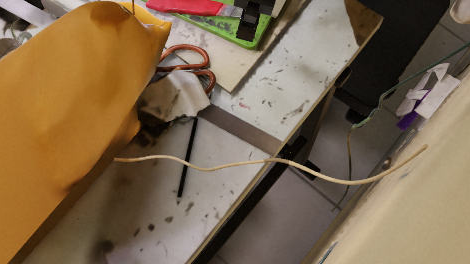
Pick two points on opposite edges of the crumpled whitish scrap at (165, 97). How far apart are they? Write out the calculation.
Physical size: about 11.4 cm
Edge pixels: (137, 104), (203, 89)
Apparent size = sqrt((203 - 137)^2 + (104 - 89)^2) = 68 px
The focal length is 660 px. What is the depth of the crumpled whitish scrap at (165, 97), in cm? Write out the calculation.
Depth = focal length * physical size / apparent size = 660 * 11.4 / 68 = 110.6 cm
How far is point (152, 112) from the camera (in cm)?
108.6
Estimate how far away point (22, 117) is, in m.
0.873
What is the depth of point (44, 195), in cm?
86.6
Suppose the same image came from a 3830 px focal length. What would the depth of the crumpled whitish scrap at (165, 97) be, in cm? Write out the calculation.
Depth = focal length * physical size / apparent size = 3830 * 11.4 / 68 = 642.1 cm
